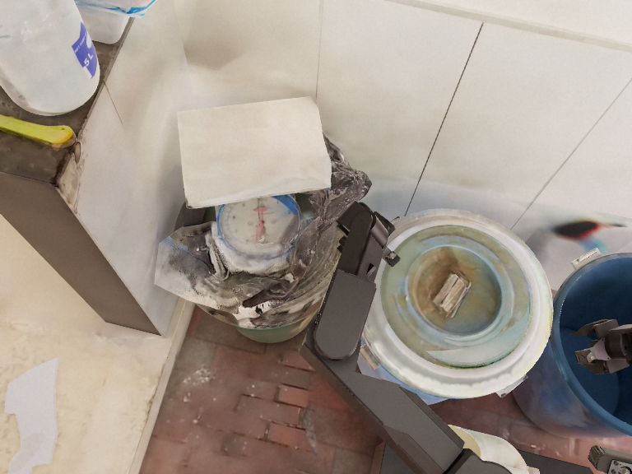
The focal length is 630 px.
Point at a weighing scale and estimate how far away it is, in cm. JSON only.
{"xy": [232, 161], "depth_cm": 136.2}
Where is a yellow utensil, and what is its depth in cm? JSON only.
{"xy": [67, 140], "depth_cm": 100.7}
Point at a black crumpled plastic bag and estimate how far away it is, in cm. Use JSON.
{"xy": [262, 281], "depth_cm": 151.0}
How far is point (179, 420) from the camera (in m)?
1.918
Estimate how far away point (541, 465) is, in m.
1.679
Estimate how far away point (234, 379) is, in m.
1.974
